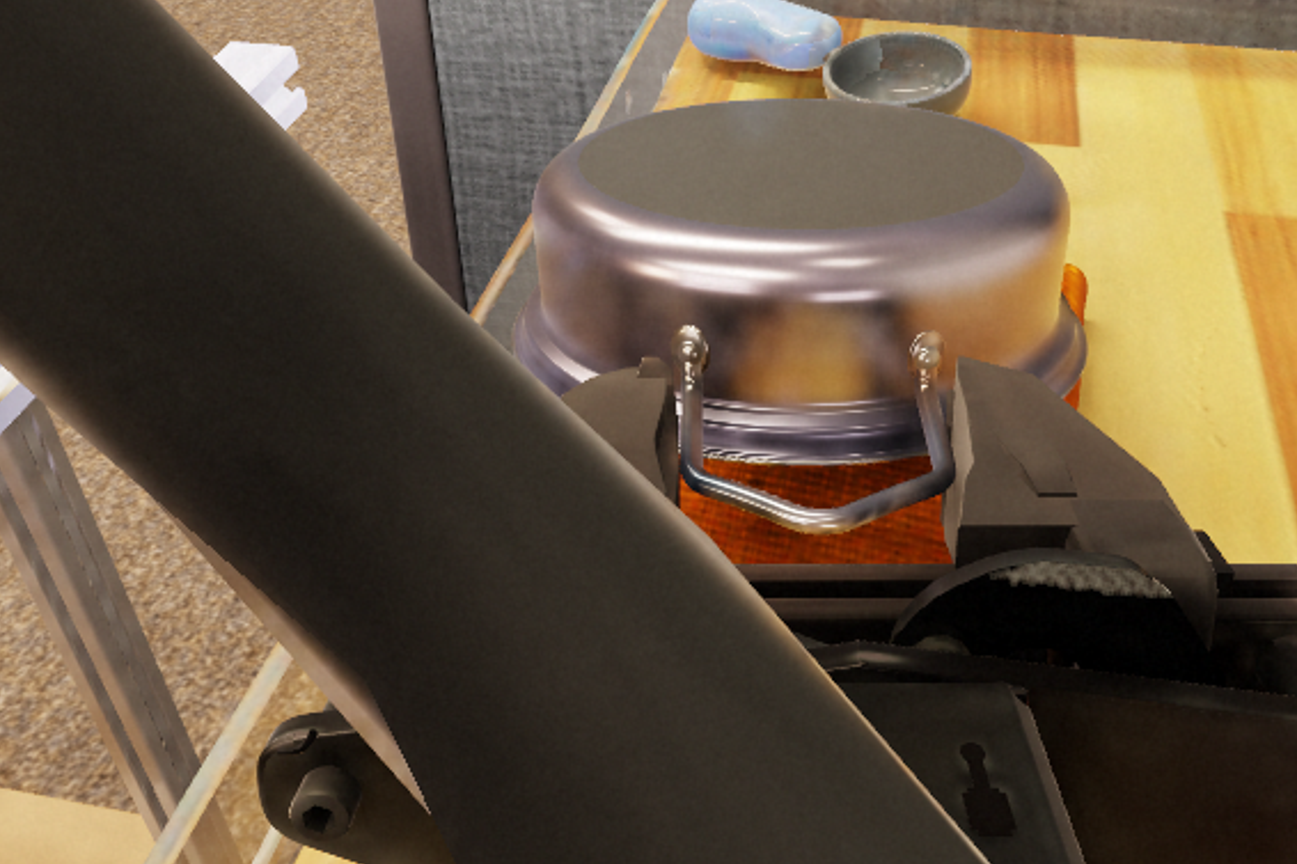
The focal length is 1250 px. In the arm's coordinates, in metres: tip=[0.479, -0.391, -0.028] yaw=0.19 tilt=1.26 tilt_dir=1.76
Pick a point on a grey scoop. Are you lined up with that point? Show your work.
Grey scoop: pixel (725, 30)
Spot straight below the gripper: (806, 578)
Offset right in the image ≈ -0.013 m
Offset up in the image ≈ 0.183 m
Image right, in the arm's axes = (cos(yaw), sin(yaw)) = (cos(0.19), sin(0.19)) = (0.982, 0.189)
Image up, in the arm's axes = (-sin(yaw), cos(yaw)) = (-0.189, 0.982)
Move = offset right × image right + offset up × image up = -0.013 × (0.982, 0.189) + 0.183 × (-0.189, 0.982) = (-0.047, 0.177) m
Goal = tip + move = (0.479, -0.391) + (-0.047, 0.177) = (0.432, -0.214) m
Distance to move = √((-0.047)² + 0.177²) = 0.183 m
Lined up (within 0.02 m)? 0.183 ≥ 0.02, so no
